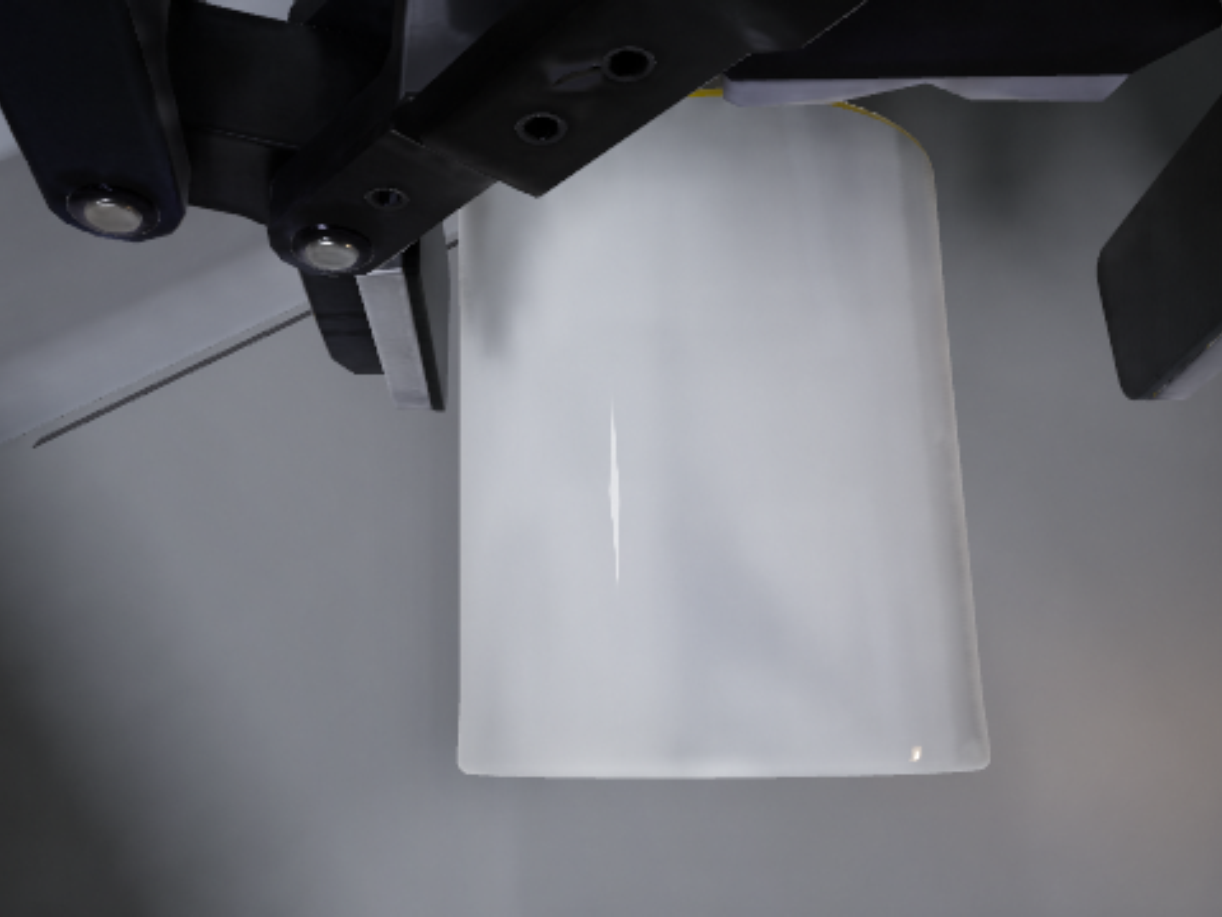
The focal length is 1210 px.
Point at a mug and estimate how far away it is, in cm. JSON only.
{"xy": [709, 401], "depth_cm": 16.4}
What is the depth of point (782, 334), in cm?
16.6
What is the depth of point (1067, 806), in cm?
26.2
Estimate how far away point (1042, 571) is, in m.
0.274
